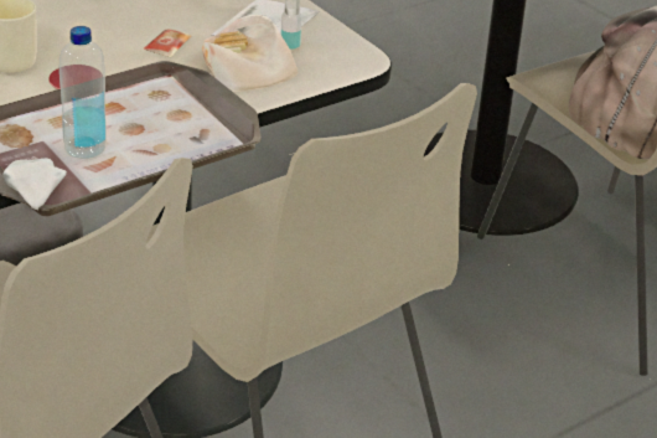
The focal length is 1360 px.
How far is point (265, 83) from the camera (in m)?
2.261
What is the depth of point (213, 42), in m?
2.315
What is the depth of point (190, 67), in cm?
227.1
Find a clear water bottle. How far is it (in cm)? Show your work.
Pixel: (81, 134)
Edge pixels: (62, 100), (105, 99)
Size in the image = √((105 - 62)² + (100 - 99)²) = 43 px
Real size ≈ 6.3 cm
Depth = focal length · real size / size in the image = 1360 · 6.3 / 43 = 199.3 cm
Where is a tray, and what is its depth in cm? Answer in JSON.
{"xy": [202, 86], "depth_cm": 222.8}
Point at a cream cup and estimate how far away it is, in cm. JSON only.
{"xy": [8, 50], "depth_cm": 225.4}
